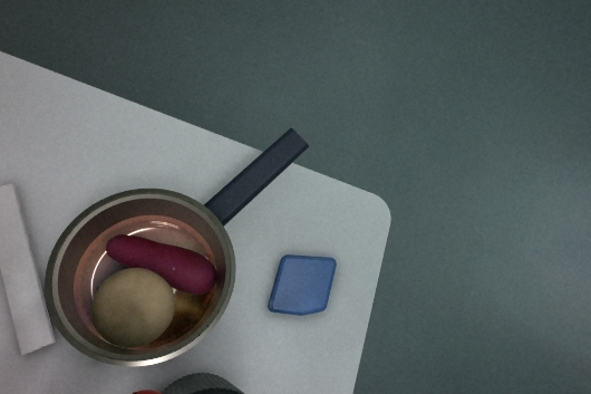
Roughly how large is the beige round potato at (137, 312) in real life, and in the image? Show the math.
Real span ~ 7.7 cm
Edge pixels: (104, 280), (160, 335)
Span in pixels = sqrt((160 - 104)**2 + (335 - 280)**2) = 78 px
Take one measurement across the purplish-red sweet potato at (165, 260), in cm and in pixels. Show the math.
Real span ~ 11.5 cm
Edge pixels: (112, 236), (215, 284)
Span in pixels = sqrt((215 - 112)**2 + (284 - 236)**2) = 114 px
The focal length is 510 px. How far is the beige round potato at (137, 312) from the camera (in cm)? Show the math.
Distance from the camera = focal length * real span / span in pixels = 510 * 7.7 / 78 = 50.3 cm
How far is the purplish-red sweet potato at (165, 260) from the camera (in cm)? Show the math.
Distance from the camera = focal length * real span / span in pixels = 510 * 11.5 / 114 = 51.4 cm
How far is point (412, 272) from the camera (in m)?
1.484
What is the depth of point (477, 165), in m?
1.683
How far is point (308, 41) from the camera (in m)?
1.597
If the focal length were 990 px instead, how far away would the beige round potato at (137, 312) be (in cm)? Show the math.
Distance from the camera = focal length * real span / span in pixels = 990 * 7.7 / 78 = 97.7 cm
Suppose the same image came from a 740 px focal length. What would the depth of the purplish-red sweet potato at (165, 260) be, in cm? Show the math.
Distance from the camera = focal length * real span / span in pixels = 740 * 11.5 / 114 = 74.6 cm
